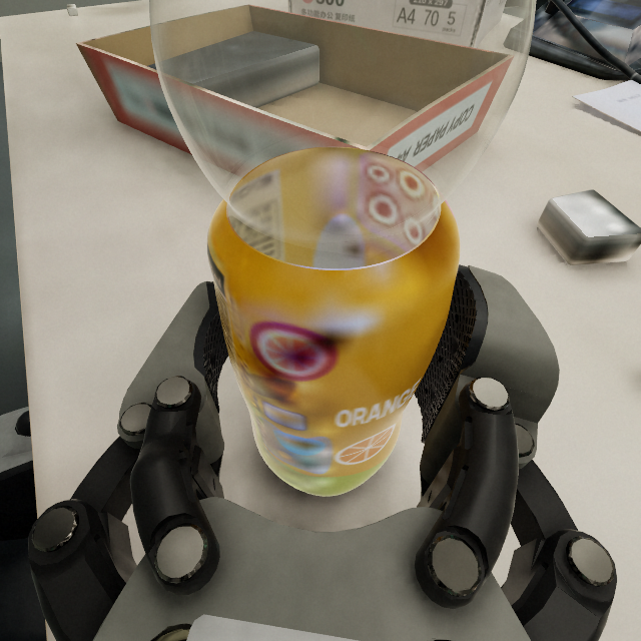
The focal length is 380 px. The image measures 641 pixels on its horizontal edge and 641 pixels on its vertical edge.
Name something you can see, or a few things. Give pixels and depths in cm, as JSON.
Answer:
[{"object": "small rounded block", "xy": [589, 241], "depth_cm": 25.0}, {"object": "juice bottle", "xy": [349, 289], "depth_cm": 7.3}, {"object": "white paper sheet", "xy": [627, 93], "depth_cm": 45.4}]

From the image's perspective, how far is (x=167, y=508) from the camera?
0.202ft

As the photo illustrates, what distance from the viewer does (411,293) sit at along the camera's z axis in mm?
76

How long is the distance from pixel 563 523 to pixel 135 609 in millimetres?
82

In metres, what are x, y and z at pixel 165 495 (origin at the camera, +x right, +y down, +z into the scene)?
(-0.025, 0.029, 0.063)

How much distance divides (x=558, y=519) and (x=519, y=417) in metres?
0.022

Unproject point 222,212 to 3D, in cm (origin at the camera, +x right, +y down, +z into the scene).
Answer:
(-2.2, -2.5, 8.7)

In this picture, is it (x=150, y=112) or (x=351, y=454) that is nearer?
(x=351, y=454)

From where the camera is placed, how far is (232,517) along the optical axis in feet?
0.223

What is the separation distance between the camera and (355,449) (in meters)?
0.128

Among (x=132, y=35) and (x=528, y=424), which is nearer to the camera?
(x=528, y=424)

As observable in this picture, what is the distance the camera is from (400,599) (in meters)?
0.060

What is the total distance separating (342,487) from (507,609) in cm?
9.8

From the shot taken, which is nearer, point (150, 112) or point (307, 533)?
point (307, 533)

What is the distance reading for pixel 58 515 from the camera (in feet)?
0.241

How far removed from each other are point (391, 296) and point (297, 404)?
42 millimetres

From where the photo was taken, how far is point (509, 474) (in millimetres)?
67

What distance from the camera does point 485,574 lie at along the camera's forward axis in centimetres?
5.8
